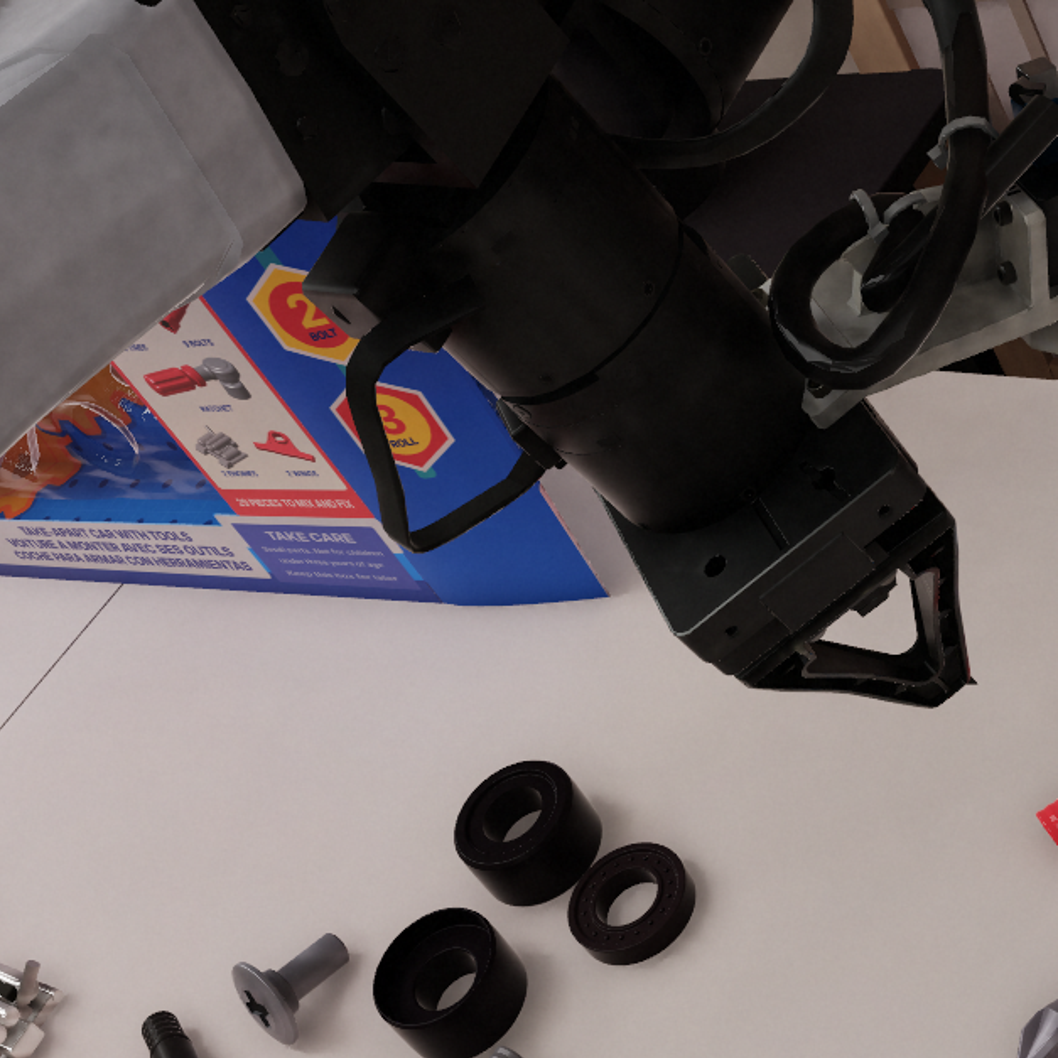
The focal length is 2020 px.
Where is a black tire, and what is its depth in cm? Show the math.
Position in the image: (537, 854)
Edges: (480, 882), (576, 785)
Size in the image = √((576 − 480)² + (882 − 785)²) = 136 px
Actual size ≈ 4.5 cm
Depth = focal length × actual size ÷ size in the image = 2020 × 4.5 ÷ 136 = 66.8 cm
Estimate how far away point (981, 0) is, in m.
1.39
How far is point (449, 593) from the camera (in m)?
0.79
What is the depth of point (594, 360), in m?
0.43
